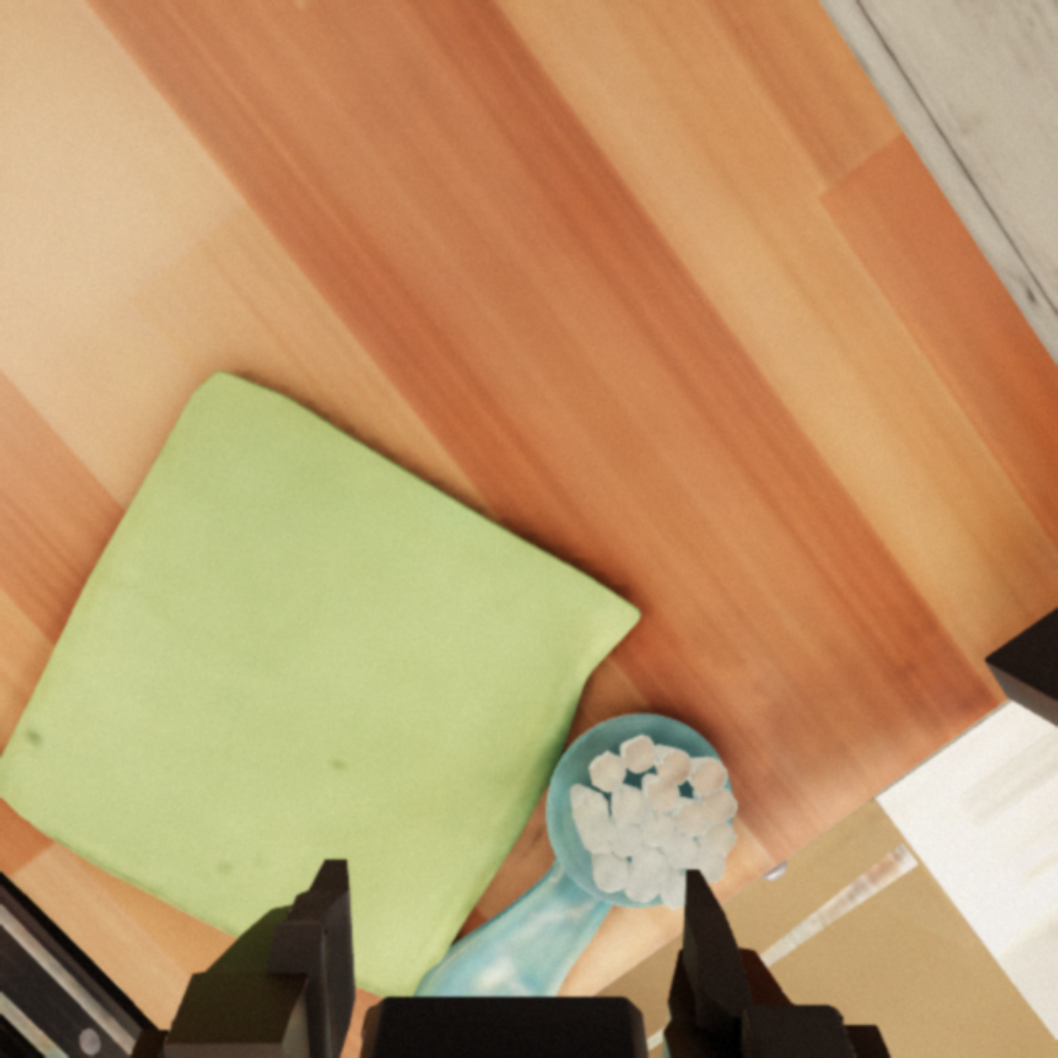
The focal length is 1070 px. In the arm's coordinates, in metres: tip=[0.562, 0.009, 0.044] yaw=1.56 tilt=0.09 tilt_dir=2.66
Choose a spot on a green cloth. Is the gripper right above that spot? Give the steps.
Green cloth: pixel (344, 662)
Going straight down, the gripper lands at: (505, 776)
Error right in the picture: about -0.032 m
Error up in the picture: about 0.027 m
Picture right, in the arm's axes = (cos(yaw), sin(yaw)) = (cos(1.56), sin(1.56)) = (0.011, 1.000)
Picture up, in the arm's axes = (-sin(yaw), cos(yaw)) = (-1.000, 0.011)
Move = error right * picture right + error up * picture up = -0.032 * (0.011, 1.000) + 0.027 * (-1.000, 0.011) = (-0.027, -0.032) m
Target = tip + move = (0.562, 0.009) + (-0.027, -0.032) = (0.535, -0.023) m
Distance to move = sqrt((-0.027)^2 + (-0.032)^2) = 0.042 m
Lined up (within 0.02 m)? 0.042 >= 0.02, so no
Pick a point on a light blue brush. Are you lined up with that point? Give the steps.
Light blue brush: pixel (637, 843)
Going straight down, the gripper lands at: (505, 776)
Error right in the picture: about 0.025 m
Error up in the picture: about -0.005 m
Picture right, in the arm's axes = (cos(yaw), sin(yaw)) = (cos(1.56), sin(1.56)) = (0.011, 1.000)
Picture up, in the arm's axes = (-sin(yaw), cos(yaw)) = (-1.000, 0.011)
Move = error right * picture right + error up * picture up = 0.025 * (0.011, 1.000) + (-0.005) * (-1.000, 0.011) = (0.005, 0.025) m
Target = tip + move = (0.562, 0.009) + (0.005, 0.025) = (0.567, 0.034) m
Distance to move = sqrt(0.005^2 + 0.025^2) = 0.025 m
Lined up (within 0.02 m)? 0.025 >= 0.02, so no
